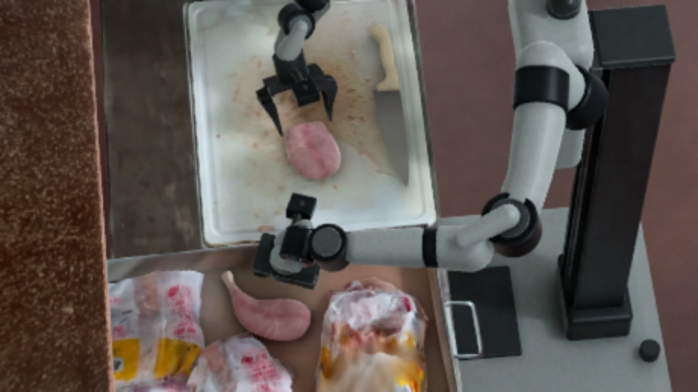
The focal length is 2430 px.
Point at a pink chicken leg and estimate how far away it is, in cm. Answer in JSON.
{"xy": [280, 327], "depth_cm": 414.7}
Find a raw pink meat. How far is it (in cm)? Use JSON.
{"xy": [306, 138], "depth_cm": 432.6}
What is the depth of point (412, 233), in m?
3.748
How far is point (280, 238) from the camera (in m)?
3.874
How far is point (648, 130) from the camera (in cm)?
422.1
